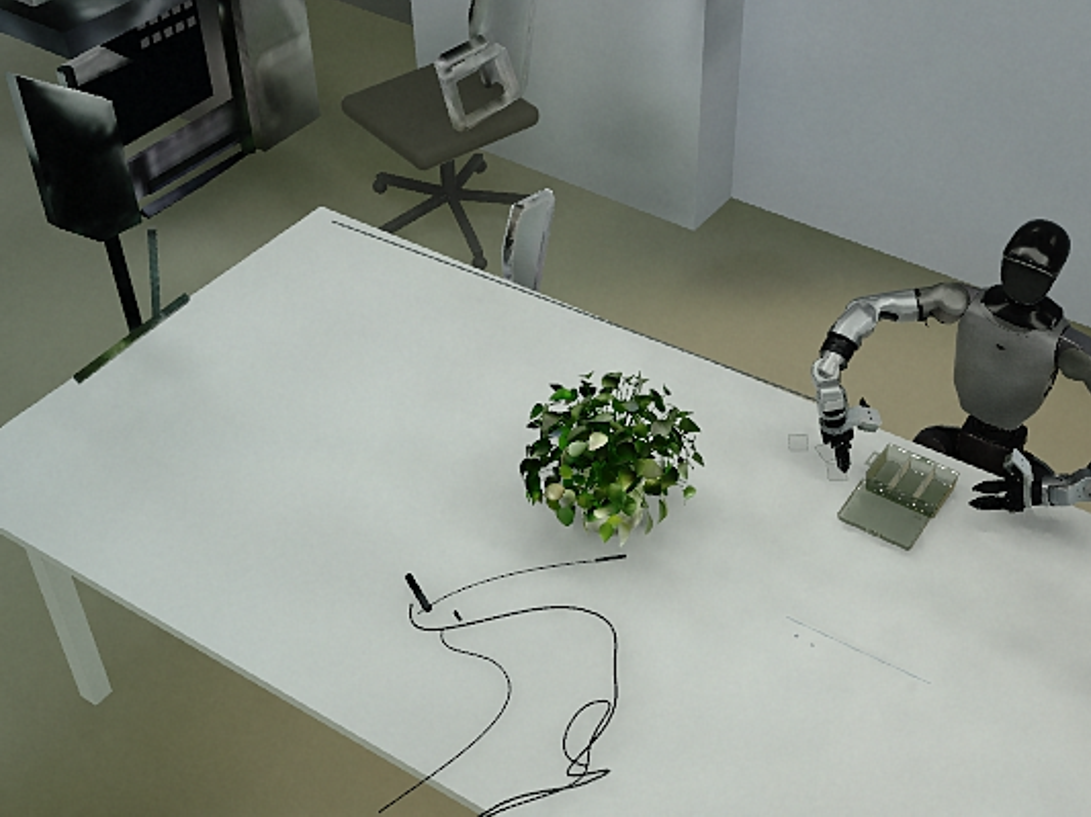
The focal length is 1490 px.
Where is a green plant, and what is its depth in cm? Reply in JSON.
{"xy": [623, 463], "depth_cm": 288.1}
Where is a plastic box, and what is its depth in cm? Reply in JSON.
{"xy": [866, 506], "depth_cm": 299.5}
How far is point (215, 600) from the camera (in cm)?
280.1
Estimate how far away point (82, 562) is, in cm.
286.7
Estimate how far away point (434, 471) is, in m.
3.07
